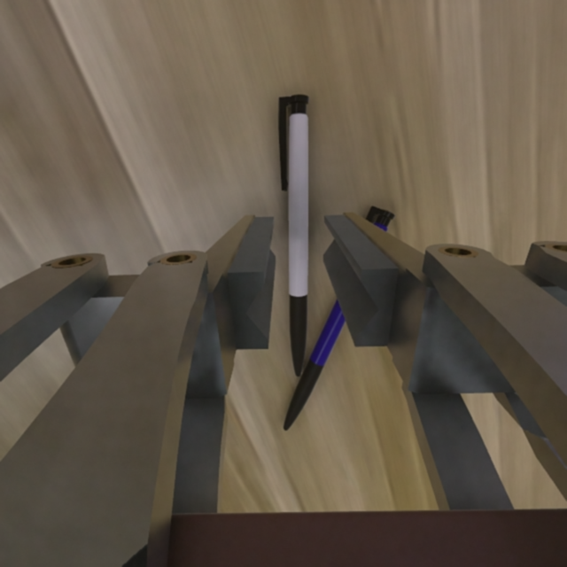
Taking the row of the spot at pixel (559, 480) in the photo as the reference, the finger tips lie above it.
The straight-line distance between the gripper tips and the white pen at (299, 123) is 5.1 cm.
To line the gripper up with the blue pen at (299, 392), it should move 0.3 cm to the right and 9.6 cm down.
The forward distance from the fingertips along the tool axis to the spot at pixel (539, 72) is 5.4 cm.
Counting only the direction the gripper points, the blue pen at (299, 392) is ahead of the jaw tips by 1.5 cm.
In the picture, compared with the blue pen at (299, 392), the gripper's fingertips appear higher.
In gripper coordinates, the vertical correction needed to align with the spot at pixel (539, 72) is 6.9 cm up.
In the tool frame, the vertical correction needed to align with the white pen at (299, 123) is 4.4 cm up.
